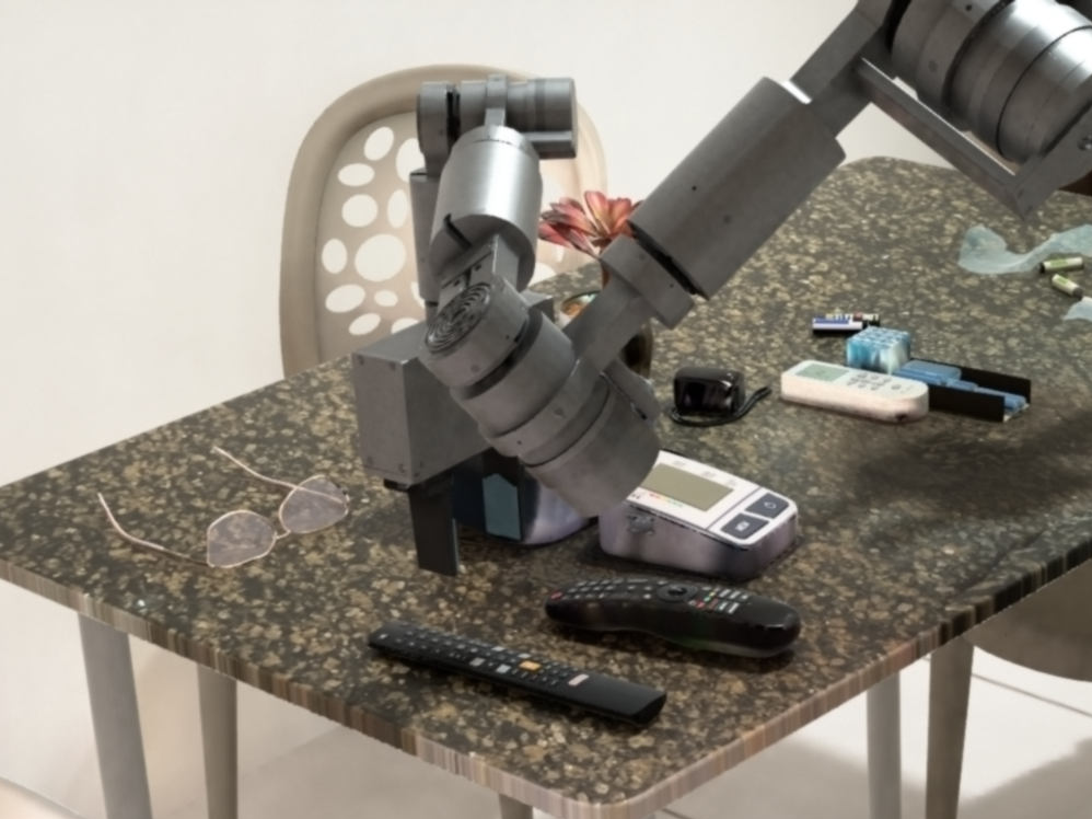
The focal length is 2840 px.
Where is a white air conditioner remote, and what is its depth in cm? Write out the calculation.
Pixel: (886, 404)
Edge pixels: (781, 376), (927, 405)
Span in pixels = √((927 - 781)² + (405 - 376)²) = 149 px
Actual span ≈ 12.9 cm
Depth = focal length · actual span / span in pixels = 2840 · 12.9 / 149 = 245.9 cm
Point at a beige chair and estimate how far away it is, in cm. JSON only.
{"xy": [391, 100], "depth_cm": 319.6}
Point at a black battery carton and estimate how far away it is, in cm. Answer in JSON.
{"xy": [968, 405], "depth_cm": 232.6}
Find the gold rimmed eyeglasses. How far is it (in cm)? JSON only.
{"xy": [227, 549], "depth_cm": 211.3}
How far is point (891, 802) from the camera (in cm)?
317.2
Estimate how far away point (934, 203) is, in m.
2.864
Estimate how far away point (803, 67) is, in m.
1.600
